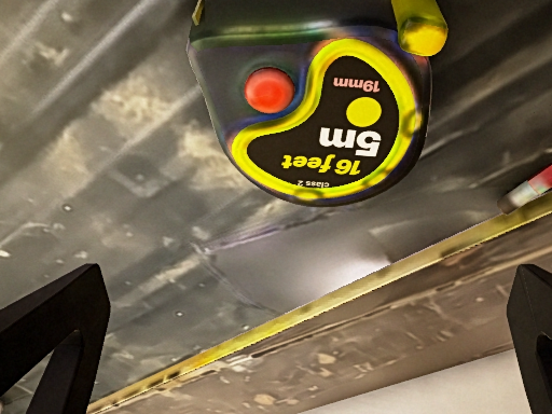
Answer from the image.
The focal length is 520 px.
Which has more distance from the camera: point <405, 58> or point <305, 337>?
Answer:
point <305, 337>
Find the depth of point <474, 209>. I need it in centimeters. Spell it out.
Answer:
twenty-three centimetres
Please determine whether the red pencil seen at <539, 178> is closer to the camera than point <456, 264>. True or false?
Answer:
true
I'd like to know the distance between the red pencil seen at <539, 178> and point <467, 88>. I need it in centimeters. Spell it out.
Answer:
five centimetres
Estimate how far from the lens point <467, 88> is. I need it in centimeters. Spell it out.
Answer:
nineteen centimetres
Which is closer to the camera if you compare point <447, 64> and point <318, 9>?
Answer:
point <318, 9>
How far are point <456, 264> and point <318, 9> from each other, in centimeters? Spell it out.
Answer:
fifteen centimetres
